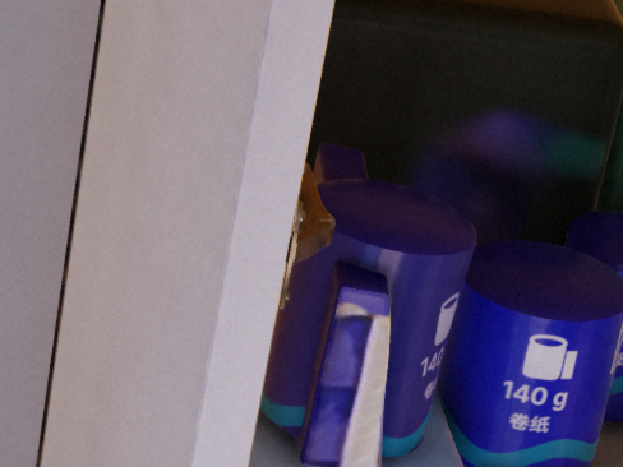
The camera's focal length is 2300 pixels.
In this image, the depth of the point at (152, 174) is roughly 1.17 m.
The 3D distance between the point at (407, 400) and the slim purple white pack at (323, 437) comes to 0.05 m.
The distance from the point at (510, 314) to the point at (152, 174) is 0.27 m.
